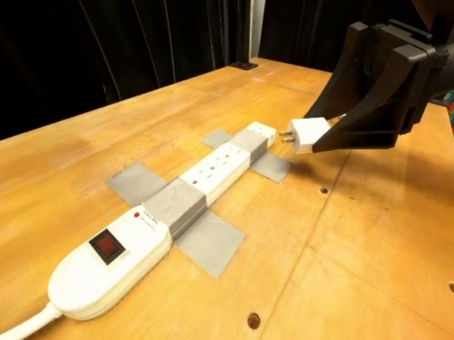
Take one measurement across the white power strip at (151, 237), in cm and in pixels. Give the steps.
Actual size ≈ 5.4 cm
Endpoints: (126, 212), (167, 252)
Size in pixels = √((167 − 126)² + (252 − 212)²) = 57 px
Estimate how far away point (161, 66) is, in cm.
55.3
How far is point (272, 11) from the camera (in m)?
0.680
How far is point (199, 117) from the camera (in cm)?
39.6
